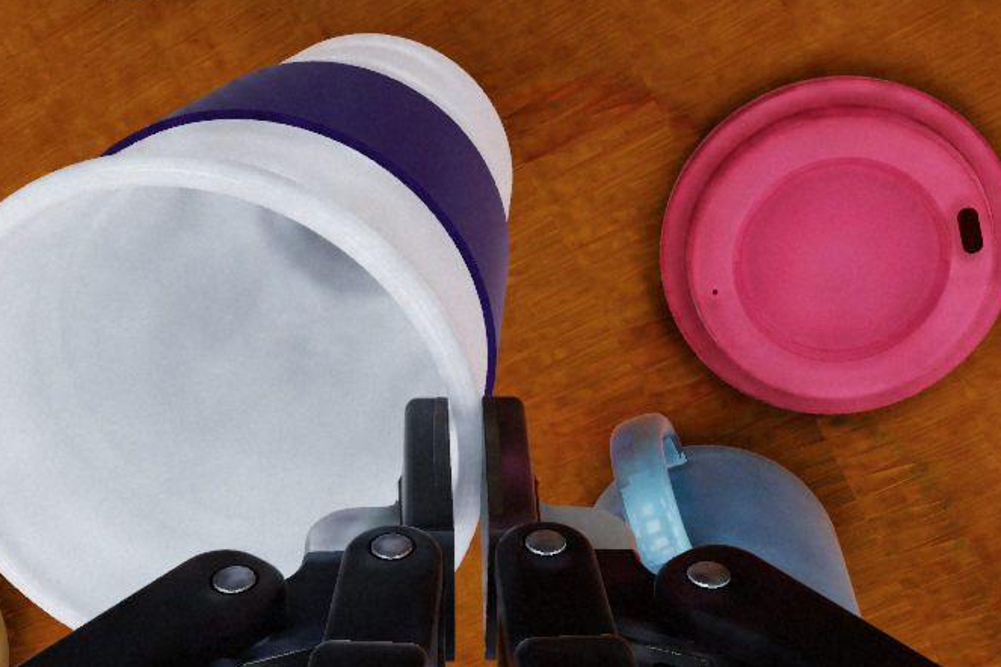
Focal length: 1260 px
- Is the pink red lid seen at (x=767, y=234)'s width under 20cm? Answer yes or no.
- Yes
